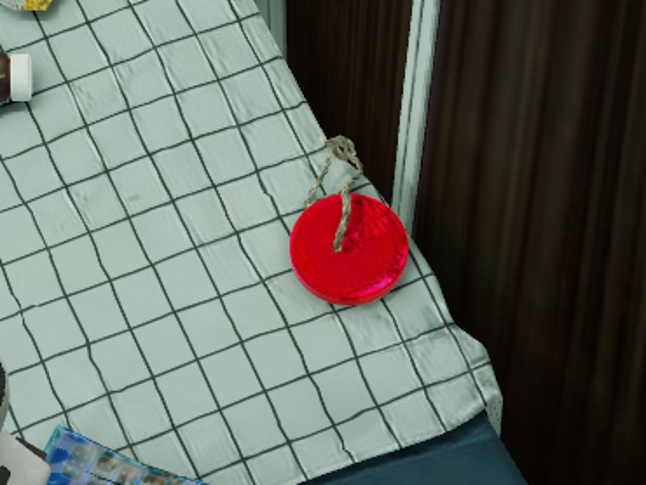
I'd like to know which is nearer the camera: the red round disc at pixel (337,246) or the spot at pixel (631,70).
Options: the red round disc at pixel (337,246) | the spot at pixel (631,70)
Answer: the spot at pixel (631,70)
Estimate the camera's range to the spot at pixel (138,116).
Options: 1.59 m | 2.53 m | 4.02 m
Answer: 2.53 m
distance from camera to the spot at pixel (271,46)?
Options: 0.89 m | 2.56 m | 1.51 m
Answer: 2.56 m
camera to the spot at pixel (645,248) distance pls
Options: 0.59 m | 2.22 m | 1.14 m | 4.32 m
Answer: 2.22 m
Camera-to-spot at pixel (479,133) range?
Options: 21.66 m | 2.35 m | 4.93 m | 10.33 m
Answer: 2.35 m
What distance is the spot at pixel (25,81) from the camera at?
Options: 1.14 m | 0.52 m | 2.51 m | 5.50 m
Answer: 2.51 m
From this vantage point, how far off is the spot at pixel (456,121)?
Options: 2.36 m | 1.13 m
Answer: 2.36 m
